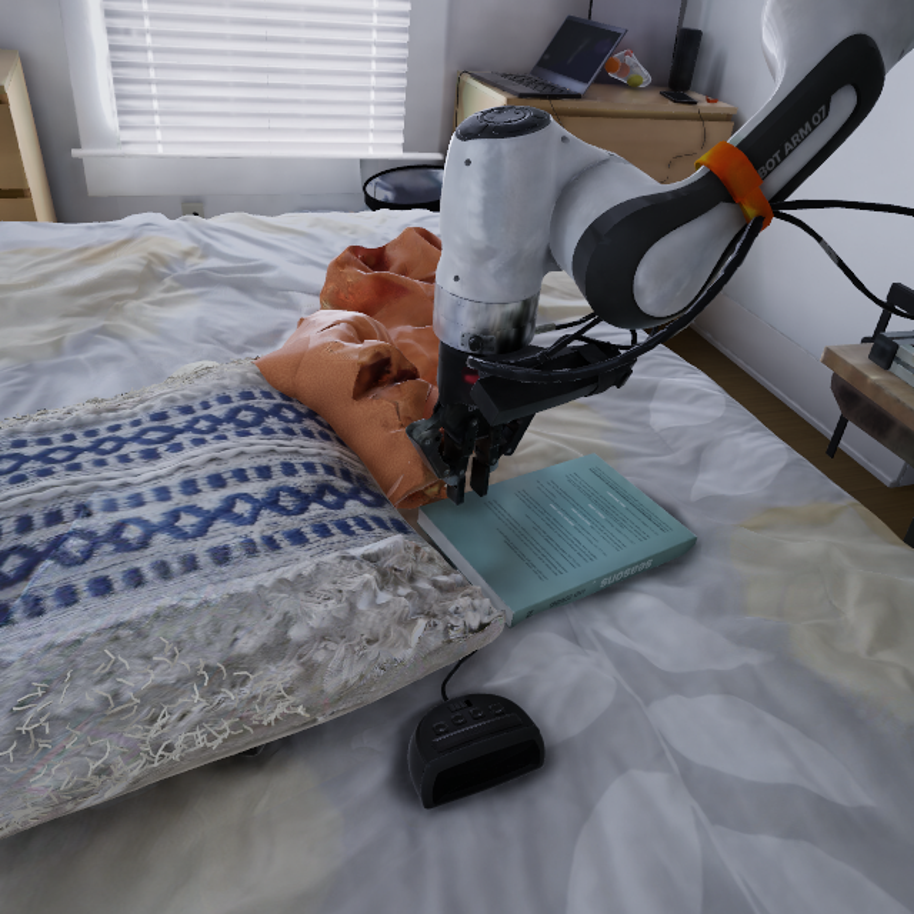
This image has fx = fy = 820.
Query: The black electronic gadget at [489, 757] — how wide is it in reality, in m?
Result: 0.097
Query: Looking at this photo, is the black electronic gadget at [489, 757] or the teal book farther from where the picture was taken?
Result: teal book
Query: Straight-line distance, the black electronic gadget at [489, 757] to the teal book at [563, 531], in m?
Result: 0.273
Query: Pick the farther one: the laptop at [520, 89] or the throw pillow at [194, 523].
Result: laptop
